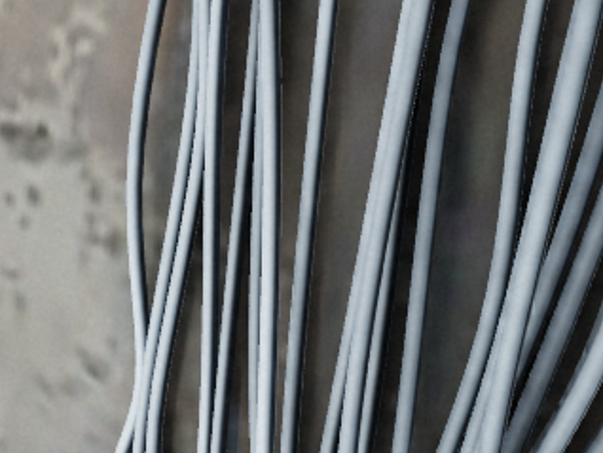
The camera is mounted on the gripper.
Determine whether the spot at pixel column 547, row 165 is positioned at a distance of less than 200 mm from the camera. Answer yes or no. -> Yes.
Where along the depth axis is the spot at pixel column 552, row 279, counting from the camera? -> ~101 mm.
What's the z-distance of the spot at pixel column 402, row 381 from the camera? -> ~108 mm.
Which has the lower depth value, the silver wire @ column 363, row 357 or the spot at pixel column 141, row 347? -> The silver wire @ column 363, row 357.
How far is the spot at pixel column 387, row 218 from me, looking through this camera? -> ~105 mm.
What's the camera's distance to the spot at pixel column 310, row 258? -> ~122 mm.
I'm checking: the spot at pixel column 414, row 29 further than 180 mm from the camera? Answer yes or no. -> No.
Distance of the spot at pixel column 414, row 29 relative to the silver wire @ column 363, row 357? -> ~54 mm.
